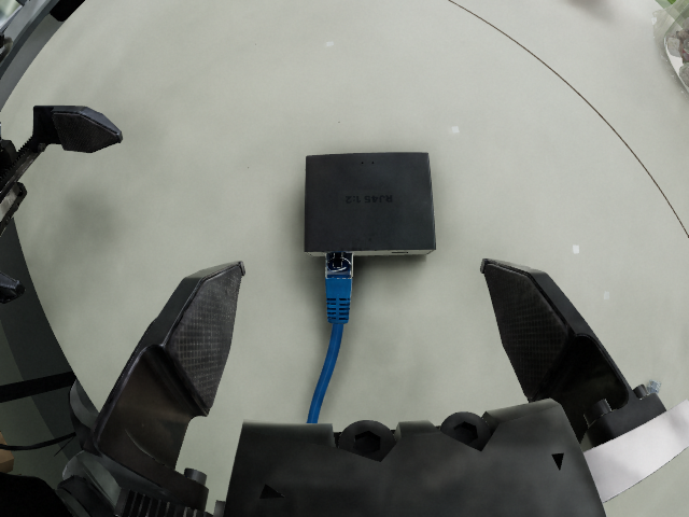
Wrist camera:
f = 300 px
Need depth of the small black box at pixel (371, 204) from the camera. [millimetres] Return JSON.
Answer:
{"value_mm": 127}
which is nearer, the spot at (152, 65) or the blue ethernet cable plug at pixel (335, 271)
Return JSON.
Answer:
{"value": "blue ethernet cable plug at pixel (335, 271)"}
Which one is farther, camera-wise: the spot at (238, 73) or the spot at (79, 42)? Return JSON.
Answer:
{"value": "spot at (79, 42)"}
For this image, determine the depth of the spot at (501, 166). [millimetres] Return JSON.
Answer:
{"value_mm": 144}
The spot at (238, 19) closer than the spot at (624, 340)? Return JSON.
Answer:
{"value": false}
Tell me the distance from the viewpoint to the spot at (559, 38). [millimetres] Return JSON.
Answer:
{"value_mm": 150}
